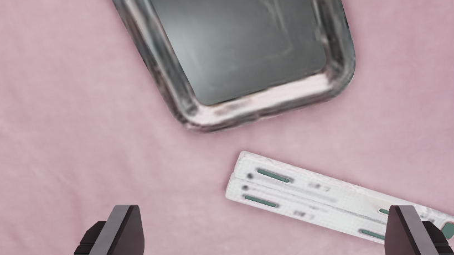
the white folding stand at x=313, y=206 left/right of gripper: right
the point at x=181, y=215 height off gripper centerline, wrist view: down by 23 cm
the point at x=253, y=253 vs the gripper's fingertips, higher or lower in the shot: lower
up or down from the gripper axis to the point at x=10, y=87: down
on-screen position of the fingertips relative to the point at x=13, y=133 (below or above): below
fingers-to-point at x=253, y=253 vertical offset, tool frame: down by 29 cm
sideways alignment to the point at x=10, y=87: left by 26 cm
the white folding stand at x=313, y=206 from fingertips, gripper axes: right by 5 cm, then down by 20 cm, then forward by 26 cm
